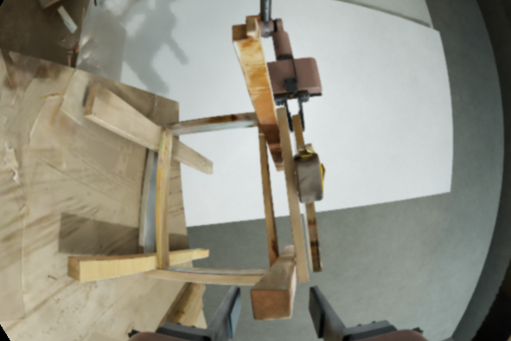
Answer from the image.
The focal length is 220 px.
- Along the approach axis only, how far from the fingertips to the wide white board at pixel column 312, row 231? [cm] Answer in a sentence.
- The along-axis distance from the fingertips to the wide white board at pixel column 312, row 231 works out to 22.9 centimeters.
- Along the approach axis only, how far from the fingertips to the wooden slat at pixel column 159, row 189? [cm] Answer in a sentence.
- The along-axis distance from the fingertips to the wooden slat at pixel column 159, row 189 works out to 19.1 centimeters.
- Along the approach axis only, how far from the fingertips to the yellow tape measure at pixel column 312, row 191? [cm] Answer in a sentence.
- The along-axis distance from the fingertips to the yellow tape measure works out to 15.6 centimeters.
- Along the approach axis only, how far from the fingertips to the spot at column 295, row 232? [cm] Answer in a sentence.
- The along-axis distance from the fingertips to the spot at column 295, row 232 works out to 15.6 centimeters.
